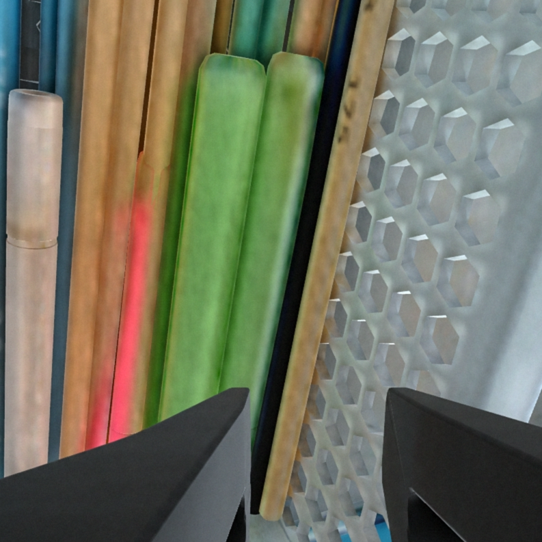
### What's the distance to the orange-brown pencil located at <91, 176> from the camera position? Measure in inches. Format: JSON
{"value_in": 5.8}

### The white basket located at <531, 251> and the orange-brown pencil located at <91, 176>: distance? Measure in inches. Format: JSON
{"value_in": 4.0}

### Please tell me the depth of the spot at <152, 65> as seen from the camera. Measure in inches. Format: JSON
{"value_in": 5.6}

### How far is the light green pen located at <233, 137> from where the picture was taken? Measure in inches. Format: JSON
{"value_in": 5.7}

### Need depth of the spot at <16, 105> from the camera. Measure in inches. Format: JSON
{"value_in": 5.2}

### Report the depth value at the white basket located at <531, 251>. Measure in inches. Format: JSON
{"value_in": 4.2}

